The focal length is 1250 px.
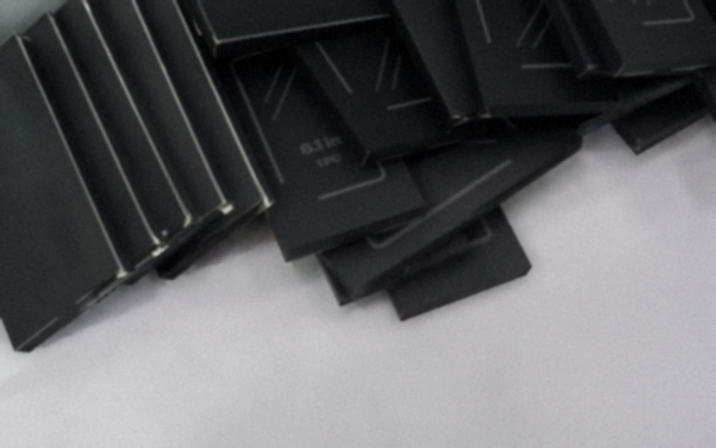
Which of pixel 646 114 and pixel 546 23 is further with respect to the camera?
pixel 646 114

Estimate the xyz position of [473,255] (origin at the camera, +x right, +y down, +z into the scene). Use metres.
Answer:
(0.076, 0.021, 0.819)

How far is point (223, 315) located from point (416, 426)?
0.465ft

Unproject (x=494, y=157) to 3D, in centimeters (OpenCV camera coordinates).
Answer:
(8.8, -4.3, 80.8)

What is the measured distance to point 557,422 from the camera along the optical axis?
0.79m

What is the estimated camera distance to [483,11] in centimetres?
80.9

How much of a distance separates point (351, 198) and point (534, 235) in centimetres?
14.4

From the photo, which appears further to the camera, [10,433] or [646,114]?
[646,114]

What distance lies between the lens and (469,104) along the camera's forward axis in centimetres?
78.8

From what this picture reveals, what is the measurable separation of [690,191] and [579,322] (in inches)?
5.31

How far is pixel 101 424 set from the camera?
2.492 ft

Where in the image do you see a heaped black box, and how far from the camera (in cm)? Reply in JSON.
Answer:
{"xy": [399, 118], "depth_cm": 79.0}

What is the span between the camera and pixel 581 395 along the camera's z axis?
797 mm

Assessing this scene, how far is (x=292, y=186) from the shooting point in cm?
78.2

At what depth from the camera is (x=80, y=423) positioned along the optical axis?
75.9cm

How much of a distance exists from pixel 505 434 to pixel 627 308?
0.12 meters

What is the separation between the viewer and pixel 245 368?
0.78m
